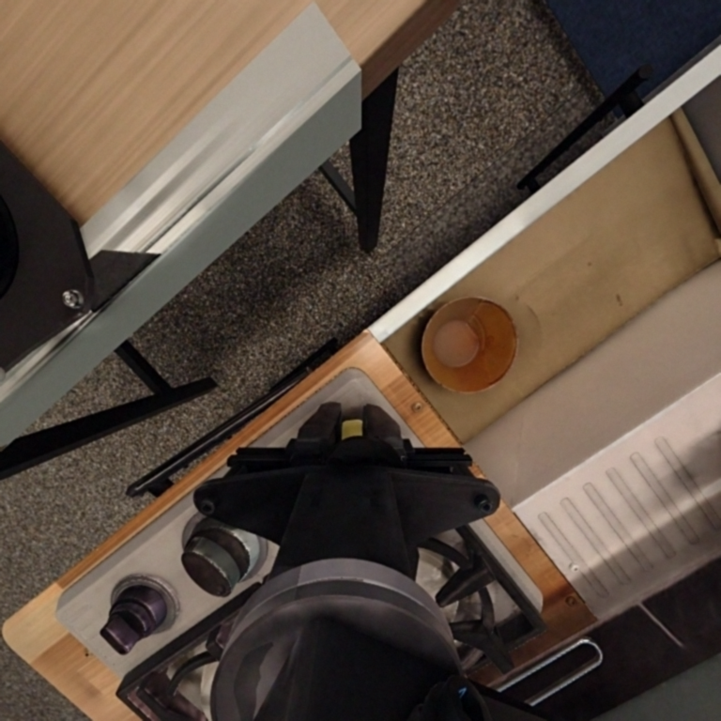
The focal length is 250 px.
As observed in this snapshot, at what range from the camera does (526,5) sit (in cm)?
57.2

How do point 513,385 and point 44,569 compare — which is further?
point 44,569

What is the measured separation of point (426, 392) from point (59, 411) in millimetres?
1095

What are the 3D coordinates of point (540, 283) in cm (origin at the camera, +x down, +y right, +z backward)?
(-7.5, 17.6, -24.2)

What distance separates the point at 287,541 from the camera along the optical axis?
0.055 meters

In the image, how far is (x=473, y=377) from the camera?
0.235 m

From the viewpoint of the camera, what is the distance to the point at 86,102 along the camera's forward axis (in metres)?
0.146

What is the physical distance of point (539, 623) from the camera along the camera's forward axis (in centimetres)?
16.0

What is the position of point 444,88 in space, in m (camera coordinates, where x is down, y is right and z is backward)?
(-0.660, 0.204, -0.600)

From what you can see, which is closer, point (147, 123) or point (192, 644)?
point (147, 123)

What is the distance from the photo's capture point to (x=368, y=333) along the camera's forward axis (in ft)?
0.519

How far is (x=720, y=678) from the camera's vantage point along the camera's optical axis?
0.122 meters

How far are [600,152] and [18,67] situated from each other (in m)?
0.347

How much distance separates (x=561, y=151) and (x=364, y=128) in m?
0.306

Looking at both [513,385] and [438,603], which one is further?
[513,385]

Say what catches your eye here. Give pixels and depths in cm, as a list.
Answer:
- knob (133,602): 16.5 cm
- orange bowl (483,328): 23.8 cm

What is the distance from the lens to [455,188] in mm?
629
